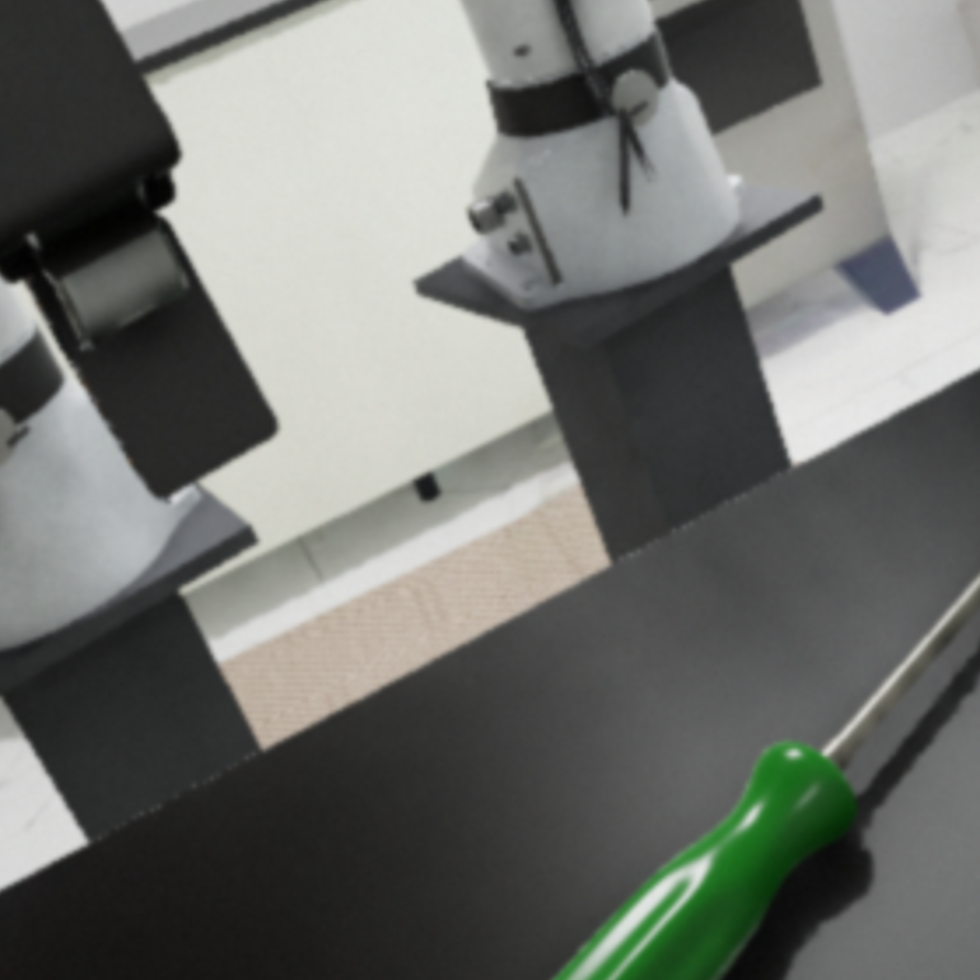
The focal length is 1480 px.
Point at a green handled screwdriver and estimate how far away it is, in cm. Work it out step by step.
Pixel: (677, 946)
Edge pixels: (765, 749), (850, 822)
Span in pixels = sqrt((850 - 765)^2 + (822 - 749)^2) = 112 px
Real span ≈ 2.3 cm
Depth = focal length * real span / span in pixels = 1480 * 2.3 / 112 = 30.4 cm
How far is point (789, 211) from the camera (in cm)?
96.1
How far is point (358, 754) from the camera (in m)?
0.419
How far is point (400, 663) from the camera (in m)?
2.216
